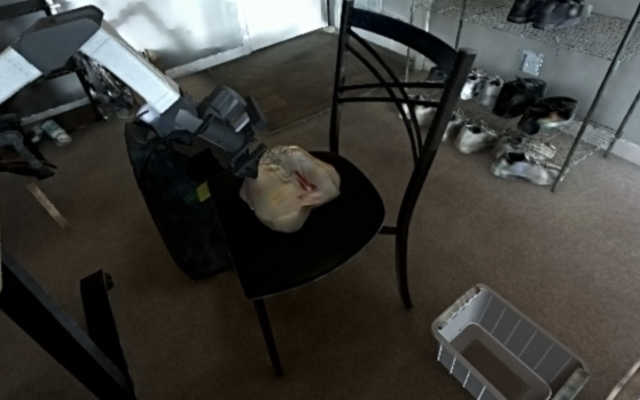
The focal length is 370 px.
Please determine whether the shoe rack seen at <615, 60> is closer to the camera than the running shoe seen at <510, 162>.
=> yes
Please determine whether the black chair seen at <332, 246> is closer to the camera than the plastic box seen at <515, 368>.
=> yes
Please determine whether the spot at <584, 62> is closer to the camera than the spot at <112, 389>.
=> no
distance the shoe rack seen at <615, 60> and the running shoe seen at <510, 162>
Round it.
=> 0.5 m
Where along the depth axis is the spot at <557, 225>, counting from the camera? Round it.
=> 1.6 m
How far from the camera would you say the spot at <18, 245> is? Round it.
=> 1.6 m
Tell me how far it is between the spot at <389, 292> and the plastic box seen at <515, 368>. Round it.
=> 0.4 m
